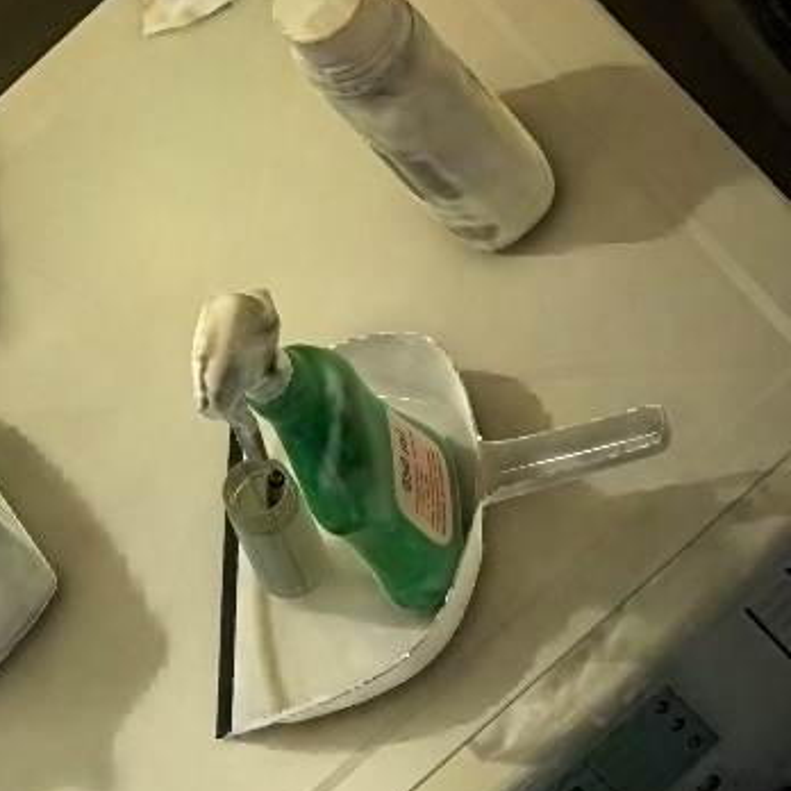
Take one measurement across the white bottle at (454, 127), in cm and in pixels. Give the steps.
Actual size ~ 7.8 cm
Endpoints: (398, 179), (493, 93)
Size in the image = sqrt((493 - 398)**2 + (179 - 93)**2) = 128 px
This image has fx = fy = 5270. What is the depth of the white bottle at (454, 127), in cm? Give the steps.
Depth = focal length * actual size / size in the image = 5270 * 7.8 / 128 = 321.1 cm
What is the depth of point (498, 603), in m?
3.117
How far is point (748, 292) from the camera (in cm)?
312.3
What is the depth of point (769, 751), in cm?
312.3
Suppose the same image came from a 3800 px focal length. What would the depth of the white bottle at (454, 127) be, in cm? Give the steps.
Depth = focal length * actual size / size in the image = 3800 * 7.8 / 128 = 231.6 cm
